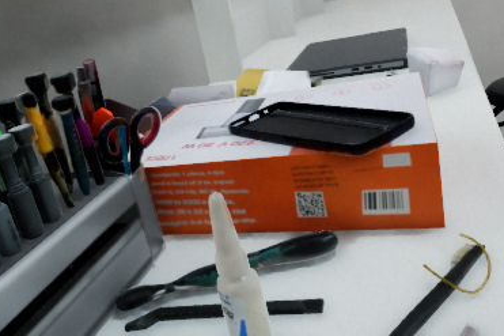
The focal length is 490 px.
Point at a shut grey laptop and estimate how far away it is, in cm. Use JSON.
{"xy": [387, 51], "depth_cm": 95.2}
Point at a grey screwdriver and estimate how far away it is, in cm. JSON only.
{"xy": [26, 221], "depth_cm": 32.4}
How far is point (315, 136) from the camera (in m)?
0.433
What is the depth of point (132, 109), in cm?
59.4
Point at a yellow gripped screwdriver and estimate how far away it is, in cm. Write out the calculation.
Pixel: (45, 150)
Edge pixels: (21, 93), (66, 185)
Span in pixels = sqrt((66 - 21)**2 + (185 - 93)**2) = 102 px
True span ~ 7.5 cm
Depth = focal length * true span / span in pixels = 490 * 7.5 / 102 = 36.0 cm
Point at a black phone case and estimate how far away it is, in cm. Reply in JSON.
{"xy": [362, 139], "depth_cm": 40.2}
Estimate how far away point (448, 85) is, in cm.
69.9
